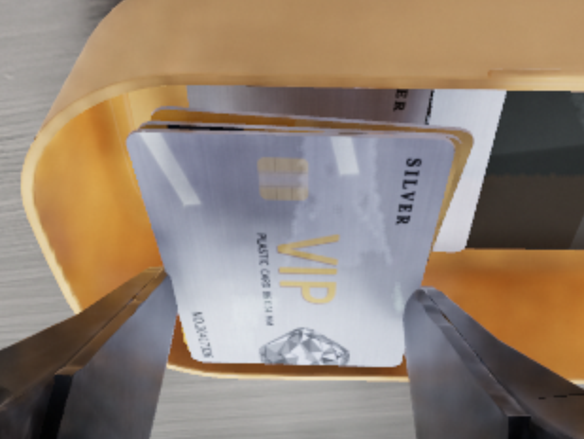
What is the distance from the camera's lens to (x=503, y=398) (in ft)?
0.28

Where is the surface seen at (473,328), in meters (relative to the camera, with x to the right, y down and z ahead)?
(0.032, 0.019, 0.116)

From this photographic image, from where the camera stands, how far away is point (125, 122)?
0.547ft

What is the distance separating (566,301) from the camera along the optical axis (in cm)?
19.0

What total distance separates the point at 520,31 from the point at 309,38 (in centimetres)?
3.7

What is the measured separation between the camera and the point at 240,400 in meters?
0.29

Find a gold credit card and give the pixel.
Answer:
(189,114)

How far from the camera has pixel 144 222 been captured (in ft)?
0.62

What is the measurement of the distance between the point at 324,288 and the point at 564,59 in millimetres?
67

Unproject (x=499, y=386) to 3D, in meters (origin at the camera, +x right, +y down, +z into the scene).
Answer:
(0.028, 0.023, 0.090)

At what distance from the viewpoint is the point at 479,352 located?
103 mm

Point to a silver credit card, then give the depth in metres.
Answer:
(280, 226), 0.126 metres

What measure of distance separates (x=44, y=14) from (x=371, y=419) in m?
0.22

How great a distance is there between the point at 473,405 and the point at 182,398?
21.5cm

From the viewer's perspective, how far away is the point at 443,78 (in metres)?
0.10

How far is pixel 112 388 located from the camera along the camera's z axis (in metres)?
0.11
